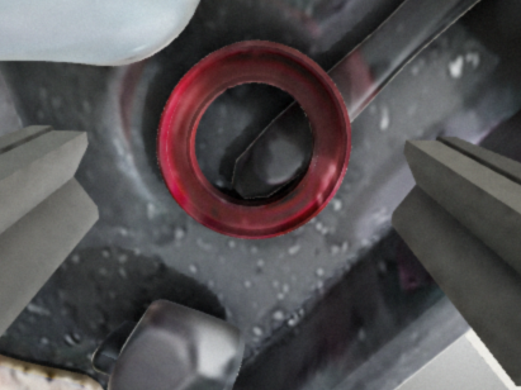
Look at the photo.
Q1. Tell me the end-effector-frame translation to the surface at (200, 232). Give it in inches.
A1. Left 0.6 inches / down 1.1 inches / forward 0.9 inches

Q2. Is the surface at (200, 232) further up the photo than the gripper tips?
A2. No

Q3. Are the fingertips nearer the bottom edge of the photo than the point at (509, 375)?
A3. No

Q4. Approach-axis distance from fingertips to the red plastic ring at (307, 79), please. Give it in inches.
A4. ~0.6 inches

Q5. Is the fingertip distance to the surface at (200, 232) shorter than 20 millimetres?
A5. No

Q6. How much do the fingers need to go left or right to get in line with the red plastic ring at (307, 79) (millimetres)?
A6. Right 17 millimetres

